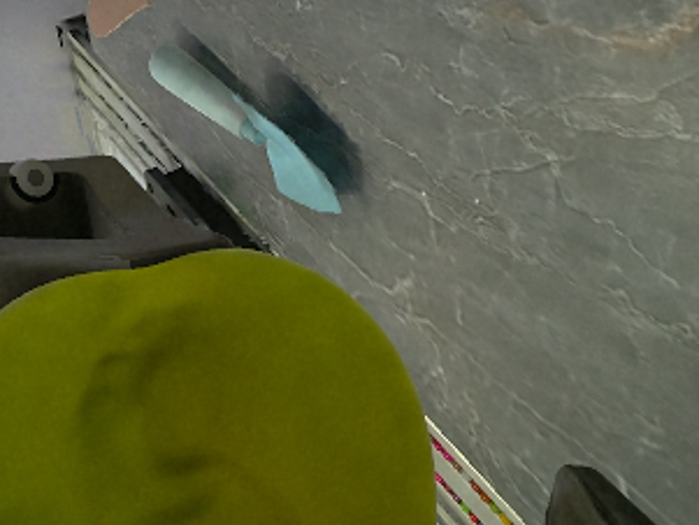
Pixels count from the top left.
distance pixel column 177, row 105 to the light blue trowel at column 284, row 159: 17.3 centimeters
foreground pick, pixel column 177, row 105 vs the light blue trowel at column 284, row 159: the light blue trowel at column 284, row 159
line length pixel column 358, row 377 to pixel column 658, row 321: 20.9 centimeters
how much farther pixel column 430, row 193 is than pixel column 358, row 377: 25.3 centimeters
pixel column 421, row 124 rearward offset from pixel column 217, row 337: 24.3 centimeters
